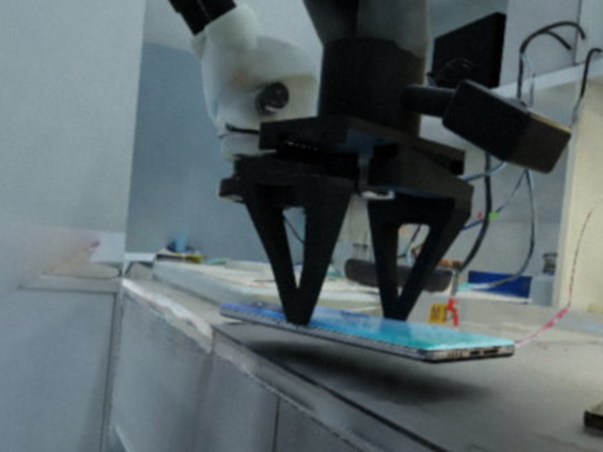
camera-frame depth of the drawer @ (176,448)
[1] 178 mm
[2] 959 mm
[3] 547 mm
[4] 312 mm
[3] 547 mm
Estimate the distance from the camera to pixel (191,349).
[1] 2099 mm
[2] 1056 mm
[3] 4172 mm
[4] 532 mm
[4] 532 mm
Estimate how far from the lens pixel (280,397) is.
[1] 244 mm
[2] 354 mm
[2] 354 mm
